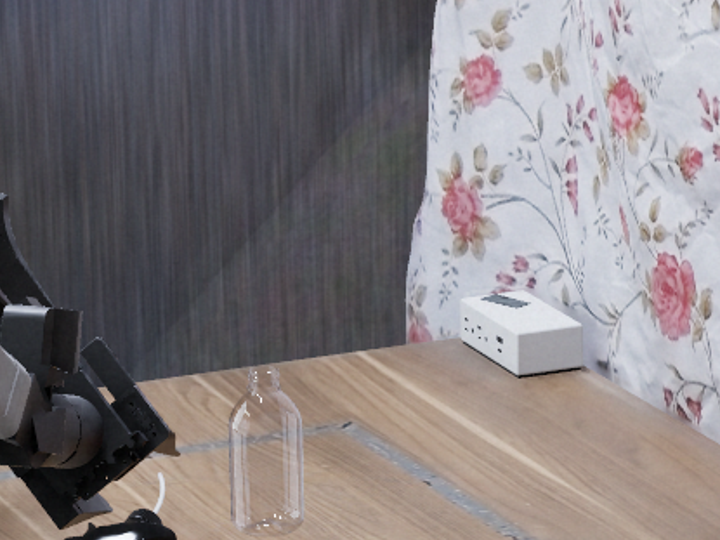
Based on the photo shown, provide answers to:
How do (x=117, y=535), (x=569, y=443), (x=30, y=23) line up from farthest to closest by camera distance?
(x=30, y=23)
(x=569, y=443)
(x=117, y=535)

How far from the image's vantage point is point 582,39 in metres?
4.025

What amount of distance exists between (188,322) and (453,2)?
1.280m

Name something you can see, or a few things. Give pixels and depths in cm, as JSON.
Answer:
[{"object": "clear dispenser bottle", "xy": [261, 513], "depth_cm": 354.7}, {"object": "white power socket box", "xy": [545, 344], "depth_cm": 398.9}]

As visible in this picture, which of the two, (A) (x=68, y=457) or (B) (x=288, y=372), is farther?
(B) (x=288, y=372)

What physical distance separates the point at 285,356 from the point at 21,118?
0.483 meters

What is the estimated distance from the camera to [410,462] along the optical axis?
3.751 meters

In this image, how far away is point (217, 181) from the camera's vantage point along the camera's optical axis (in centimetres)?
532.5

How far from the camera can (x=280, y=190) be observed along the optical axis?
5.361 m

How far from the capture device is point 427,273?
4237 millimetres

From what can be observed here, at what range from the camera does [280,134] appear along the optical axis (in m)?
5.343

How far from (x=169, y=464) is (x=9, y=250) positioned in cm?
26.5

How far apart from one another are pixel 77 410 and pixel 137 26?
199.9 cm

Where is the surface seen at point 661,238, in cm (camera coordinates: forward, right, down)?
(386.0, 27.2, -2.8)

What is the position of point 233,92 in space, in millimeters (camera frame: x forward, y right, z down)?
(5305, -157, -219)

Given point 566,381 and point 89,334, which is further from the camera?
point 89,334

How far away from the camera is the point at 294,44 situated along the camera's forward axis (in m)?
5.321

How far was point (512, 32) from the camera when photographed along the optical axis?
411.3 cm
